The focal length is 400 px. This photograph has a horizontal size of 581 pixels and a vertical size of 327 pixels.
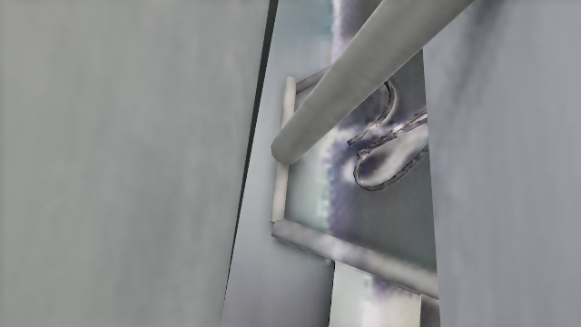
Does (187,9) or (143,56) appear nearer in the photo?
(143,56)

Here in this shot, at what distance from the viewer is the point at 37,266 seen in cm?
12.4

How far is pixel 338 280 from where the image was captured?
0.849 feet

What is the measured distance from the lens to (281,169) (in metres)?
0.300

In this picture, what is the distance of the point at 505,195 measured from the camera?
11.9 cm

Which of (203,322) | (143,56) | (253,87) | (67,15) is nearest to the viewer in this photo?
(67,15)

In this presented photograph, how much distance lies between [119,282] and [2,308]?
0.055 meters

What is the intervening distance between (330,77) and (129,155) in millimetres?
98

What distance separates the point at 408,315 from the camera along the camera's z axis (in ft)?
0.805

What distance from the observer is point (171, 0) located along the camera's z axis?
193 mm

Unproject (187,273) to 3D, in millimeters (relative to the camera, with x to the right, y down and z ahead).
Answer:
(-59, 63, 228)

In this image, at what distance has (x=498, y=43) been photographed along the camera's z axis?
124 mm

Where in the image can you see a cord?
(410, 165)

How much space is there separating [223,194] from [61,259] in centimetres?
14.7

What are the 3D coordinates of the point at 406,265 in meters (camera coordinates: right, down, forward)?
(0.078, 0.069, 0.269)

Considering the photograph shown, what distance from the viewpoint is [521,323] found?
0.355 feet

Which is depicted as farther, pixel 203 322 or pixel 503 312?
pixel 203 322
